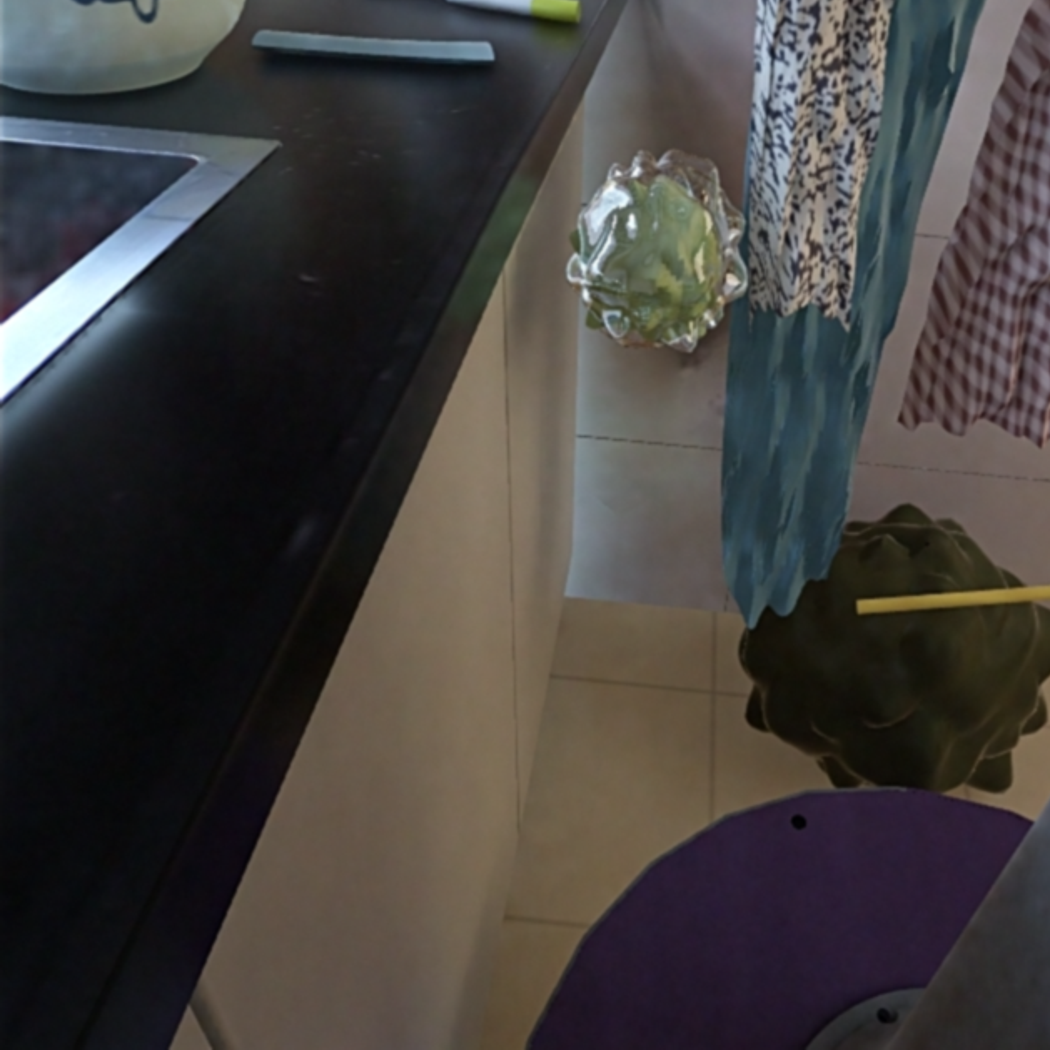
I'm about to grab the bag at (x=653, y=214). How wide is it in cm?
Roughly 10.5 centimetres.
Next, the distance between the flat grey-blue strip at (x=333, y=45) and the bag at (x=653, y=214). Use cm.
approx 20.4 centimetres
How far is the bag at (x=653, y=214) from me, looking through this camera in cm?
The bag at (x=653, y=214) sits about 54.9 centimetres away.
